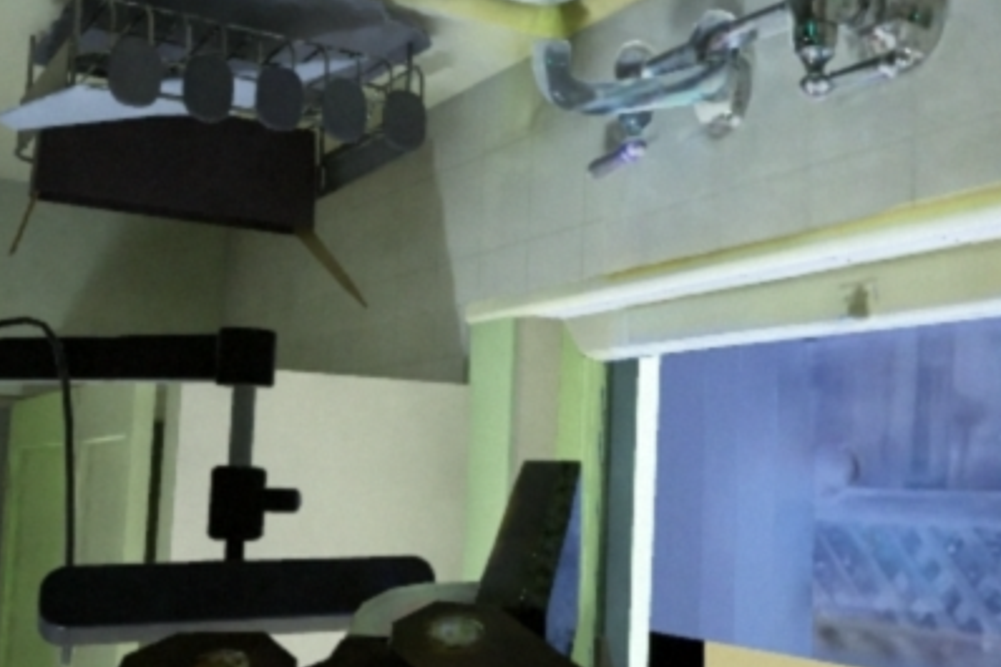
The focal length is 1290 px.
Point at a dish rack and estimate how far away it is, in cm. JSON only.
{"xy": [197, 26], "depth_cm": 129.2}
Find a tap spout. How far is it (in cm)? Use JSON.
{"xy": [609, 99], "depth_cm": 87.5}
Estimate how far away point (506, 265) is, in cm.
137.8
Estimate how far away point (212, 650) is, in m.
0.108
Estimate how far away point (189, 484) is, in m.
1.246
